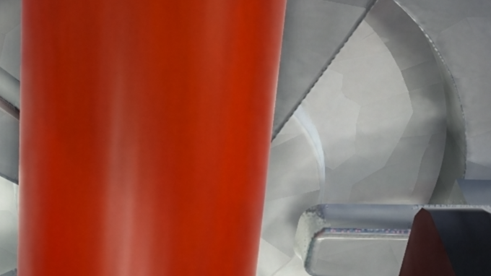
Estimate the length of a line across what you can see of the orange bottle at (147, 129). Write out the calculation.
True size ≈ 3.3 cm
Edge pixels: (19, 127), (272, 131)
Size in the image = √((272 − 19)² + (131 − 127)²) = 253 px
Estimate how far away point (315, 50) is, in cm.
14.3
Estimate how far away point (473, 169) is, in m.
0.17
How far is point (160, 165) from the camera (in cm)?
12.1
